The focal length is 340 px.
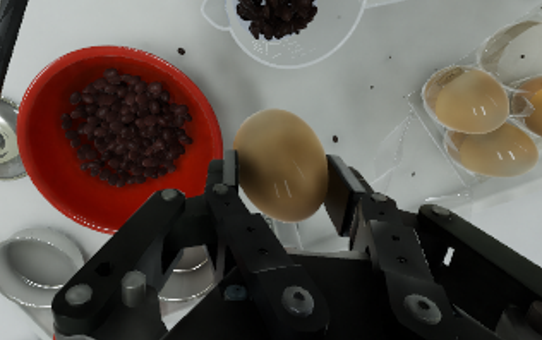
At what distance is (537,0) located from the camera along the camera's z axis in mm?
304

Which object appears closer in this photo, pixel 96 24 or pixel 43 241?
pixel 96 24

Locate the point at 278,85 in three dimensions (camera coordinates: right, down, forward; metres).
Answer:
(0.003, -0.075, 0.302)

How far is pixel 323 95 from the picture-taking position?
0.313 metres

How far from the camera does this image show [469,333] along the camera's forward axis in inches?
3.49

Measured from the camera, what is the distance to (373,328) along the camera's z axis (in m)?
0.084

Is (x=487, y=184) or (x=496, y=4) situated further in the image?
(x=487, y=184)

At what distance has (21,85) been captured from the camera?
0.266 meters

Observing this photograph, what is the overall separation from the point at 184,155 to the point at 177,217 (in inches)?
8.10

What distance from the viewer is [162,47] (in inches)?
10.70

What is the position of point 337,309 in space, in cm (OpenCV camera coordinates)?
(1.4, 3.2, 8.6)

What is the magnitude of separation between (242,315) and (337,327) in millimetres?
21

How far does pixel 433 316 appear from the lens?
7.7 centimetres

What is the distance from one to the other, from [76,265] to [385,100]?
0.341m

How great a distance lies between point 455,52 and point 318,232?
206 millimetres

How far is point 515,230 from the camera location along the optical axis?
1.373 feet

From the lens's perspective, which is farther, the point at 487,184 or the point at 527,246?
the point at 527,246
